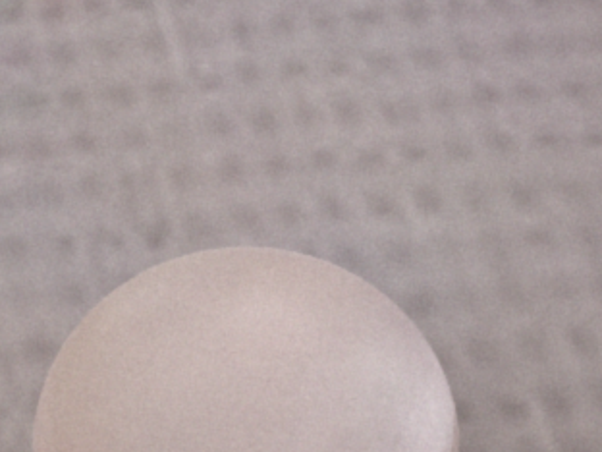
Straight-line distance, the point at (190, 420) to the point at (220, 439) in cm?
0.5
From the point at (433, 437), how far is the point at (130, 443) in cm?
4.4
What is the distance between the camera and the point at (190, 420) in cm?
39.7
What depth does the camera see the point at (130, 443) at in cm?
39.9
